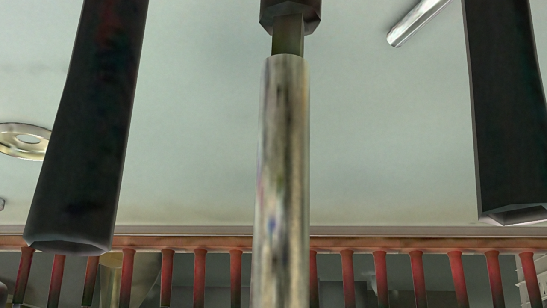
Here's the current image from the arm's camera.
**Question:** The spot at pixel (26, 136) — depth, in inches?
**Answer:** approx. 18.9 in

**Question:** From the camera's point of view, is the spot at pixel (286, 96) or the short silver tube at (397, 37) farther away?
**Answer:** the short silver tube at (397, 37)

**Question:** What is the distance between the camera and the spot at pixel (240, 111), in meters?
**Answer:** approx. 0.427 m

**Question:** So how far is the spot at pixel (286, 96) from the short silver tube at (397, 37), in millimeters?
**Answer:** approx. 213 mm

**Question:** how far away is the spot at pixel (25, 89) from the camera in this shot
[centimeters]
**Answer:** approx. 40.0 cm

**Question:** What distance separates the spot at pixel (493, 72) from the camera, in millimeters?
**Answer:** approx. 121 mm

